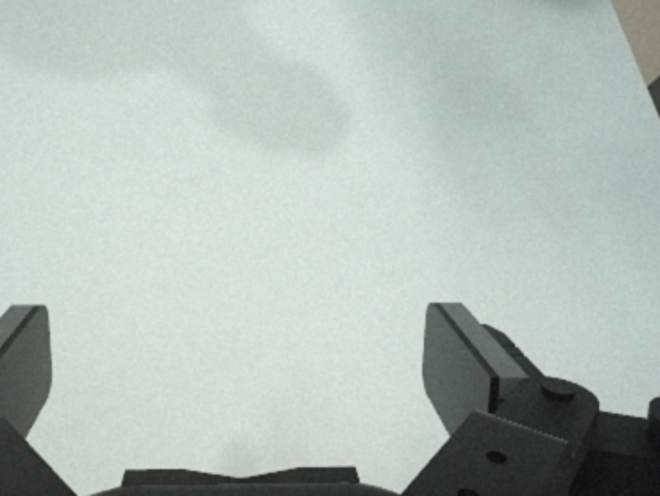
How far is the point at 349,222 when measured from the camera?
1.152ft

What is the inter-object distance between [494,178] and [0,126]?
0.28 metres

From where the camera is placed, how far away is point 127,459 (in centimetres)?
28.3

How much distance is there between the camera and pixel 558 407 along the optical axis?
0.10m

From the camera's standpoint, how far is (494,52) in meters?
0.42

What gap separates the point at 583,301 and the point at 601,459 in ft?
0.91

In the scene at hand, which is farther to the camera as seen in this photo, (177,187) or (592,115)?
(592,115)

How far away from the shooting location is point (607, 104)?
0.42m

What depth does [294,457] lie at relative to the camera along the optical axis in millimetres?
299

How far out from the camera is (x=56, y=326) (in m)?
0.29

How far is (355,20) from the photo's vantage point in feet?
1.34

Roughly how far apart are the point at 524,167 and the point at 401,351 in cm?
14.1

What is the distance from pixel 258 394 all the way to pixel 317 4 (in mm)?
250

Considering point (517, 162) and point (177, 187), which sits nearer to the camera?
point (177, 187)

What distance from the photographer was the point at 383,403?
1.044 feet

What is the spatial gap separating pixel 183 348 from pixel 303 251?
8.0 cm

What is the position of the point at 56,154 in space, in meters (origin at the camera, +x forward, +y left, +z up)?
(0.327, 0.147, 0.050)

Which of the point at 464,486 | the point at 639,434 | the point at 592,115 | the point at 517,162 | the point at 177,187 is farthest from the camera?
the point at 592,115

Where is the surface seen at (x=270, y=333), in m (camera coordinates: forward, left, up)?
(0.318, 0.030, -0.042)

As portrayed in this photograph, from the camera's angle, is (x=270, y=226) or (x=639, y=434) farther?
(x=270, y=226)

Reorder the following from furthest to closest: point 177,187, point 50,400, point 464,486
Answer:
point 177,187
point 50,400
point 464,486

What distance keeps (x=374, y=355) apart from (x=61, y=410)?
15.0cm

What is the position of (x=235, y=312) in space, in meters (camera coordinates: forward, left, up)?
(0.318, 0.048, -0.032)
